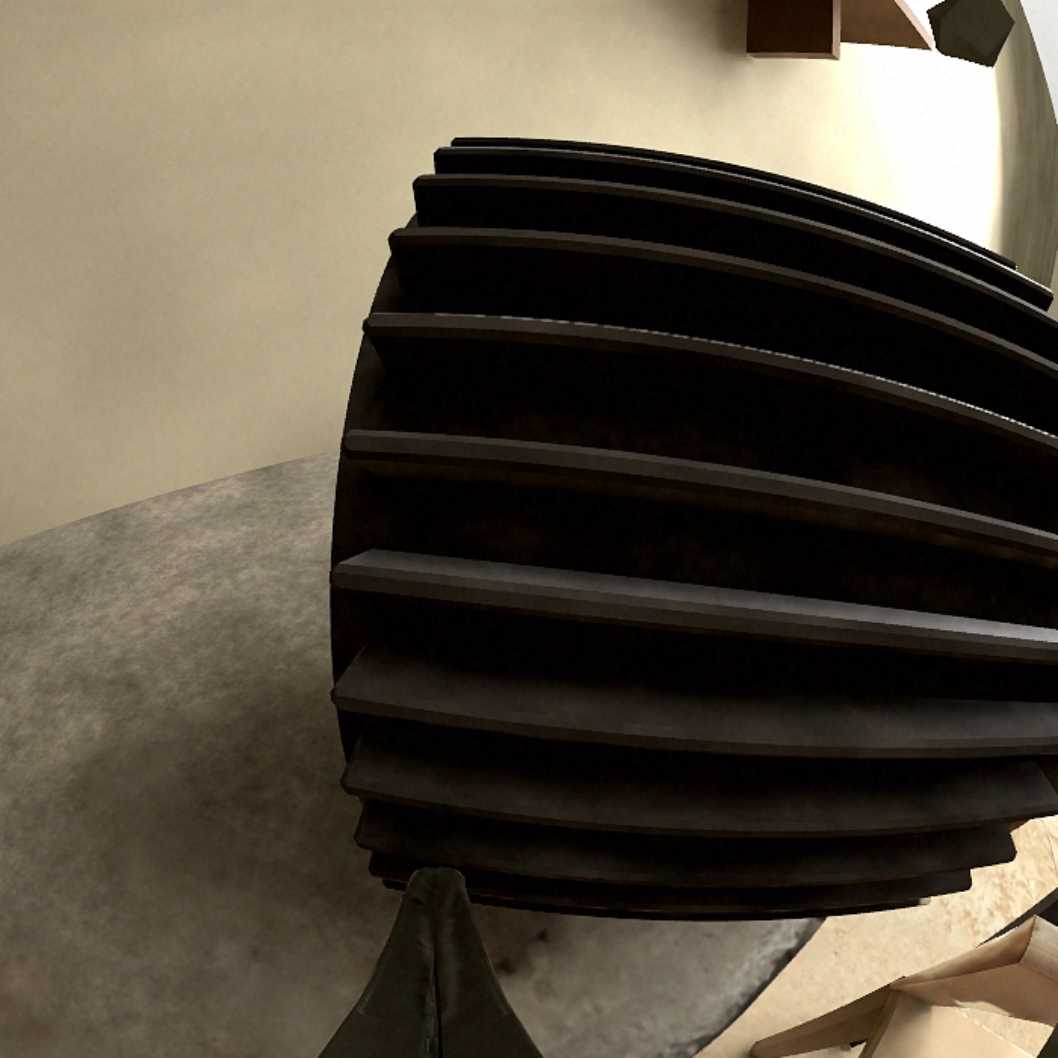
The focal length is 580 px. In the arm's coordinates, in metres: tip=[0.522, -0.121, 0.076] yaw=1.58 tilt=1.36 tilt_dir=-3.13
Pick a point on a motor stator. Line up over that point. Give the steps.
Motor stator: pixel (688, 526)
Where the gripper would land: (445, 1022)
Error right in the image ~ 0.041 m
Error up in the image ~ 0.038 m
Image right, in the arm's axes = (cos(yaw), sin(yaw)) = (cos(1.58), sin(1.58)) = (-0.009, 1.000)
Image up, in the arm's axes = (-sin(yaw), cos(yaw)) = (-1.000, -0.009)
Move = error right * image right + error up * image up = 0.041 * (-0.009, 1.000) + 0.038 * (-1.000, -0.009) = (-0.038, 0.041) m
New position = tip + move = (0.522, -0.121) + (-0.038, 0.041) = (0.484, -0.080) m
Length of the move = sqrt((-0.038)**2 + 0.041**2) = 0.056 m
Already lined up (within 0.02 m)? 0.056 >= 0.02, so no
